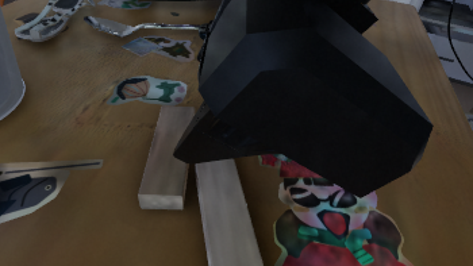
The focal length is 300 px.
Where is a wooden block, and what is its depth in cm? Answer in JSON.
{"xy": [218, 180], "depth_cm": 17.8}
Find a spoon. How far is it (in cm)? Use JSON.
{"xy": [115, 26], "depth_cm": 33.5}
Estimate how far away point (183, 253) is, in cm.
15.9
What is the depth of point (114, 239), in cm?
16.1
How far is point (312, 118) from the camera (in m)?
0.068
